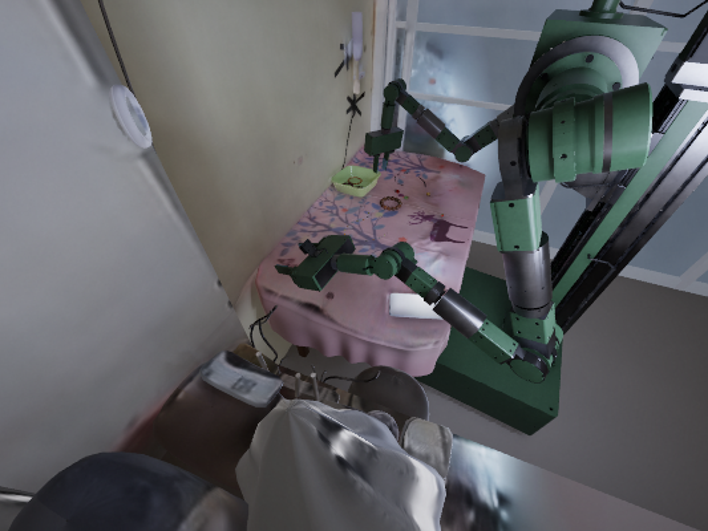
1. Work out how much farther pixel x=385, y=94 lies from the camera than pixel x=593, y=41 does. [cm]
60.3 cm
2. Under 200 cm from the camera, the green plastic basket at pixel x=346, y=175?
Yes
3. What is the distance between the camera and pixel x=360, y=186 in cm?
130.3 cm
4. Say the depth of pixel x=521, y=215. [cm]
38.5 cm
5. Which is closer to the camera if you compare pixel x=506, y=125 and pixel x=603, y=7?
Pixel x=506, y=125
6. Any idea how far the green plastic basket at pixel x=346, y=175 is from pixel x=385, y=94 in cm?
40.1 cm
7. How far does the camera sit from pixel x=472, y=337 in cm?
56.1 cm
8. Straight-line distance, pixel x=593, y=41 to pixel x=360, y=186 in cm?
95.0 cm
